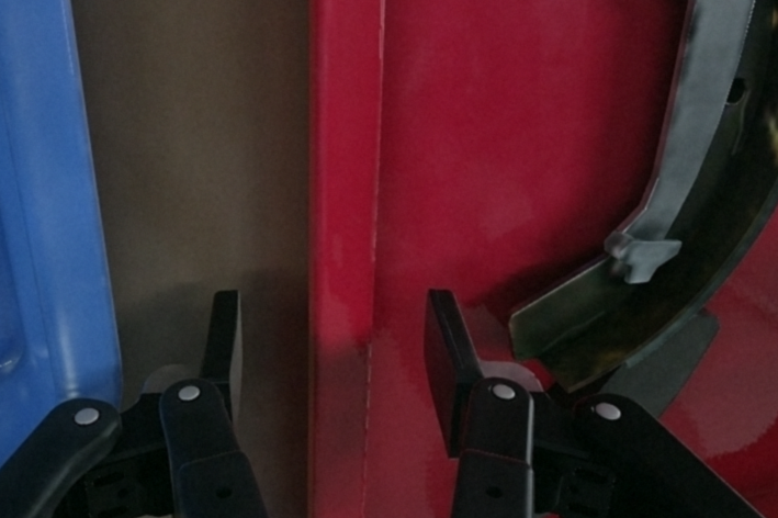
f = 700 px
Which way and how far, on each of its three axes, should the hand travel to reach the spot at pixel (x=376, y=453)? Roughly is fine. Right: 2 centimetres, down: 7 centimetres, forward: 2 centimetres.
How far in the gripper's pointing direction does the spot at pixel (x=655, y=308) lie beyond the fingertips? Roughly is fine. Roughly 2 centimetres.
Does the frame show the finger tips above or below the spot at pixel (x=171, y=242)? Below.
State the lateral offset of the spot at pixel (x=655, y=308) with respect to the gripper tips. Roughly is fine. Right: 10 centimetres.
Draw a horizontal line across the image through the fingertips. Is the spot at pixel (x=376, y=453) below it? Yes.
